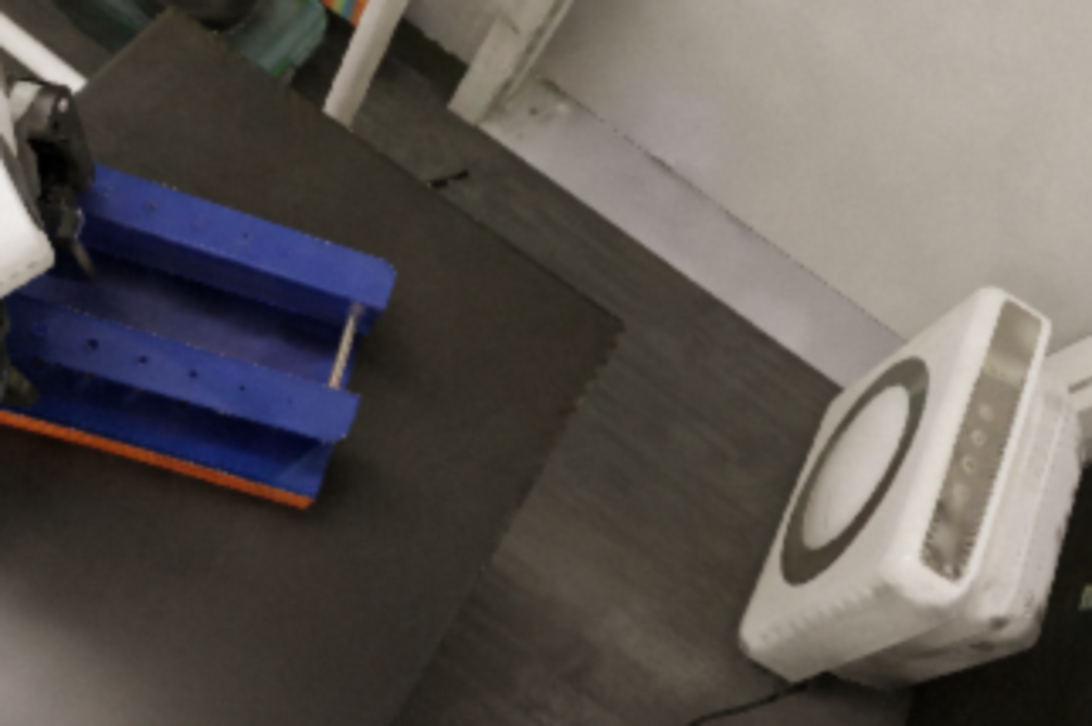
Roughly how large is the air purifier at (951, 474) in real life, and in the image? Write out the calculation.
Real span ≈ 54.9 cm
Opposite edges: (867, 684), (1021, 302)
Span in the image = sqrt((1021 - 867)^2 + (684 - 302)^2) = 412 px
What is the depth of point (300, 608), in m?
0.610
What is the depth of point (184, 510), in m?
0.607
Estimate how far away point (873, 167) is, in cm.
178.1
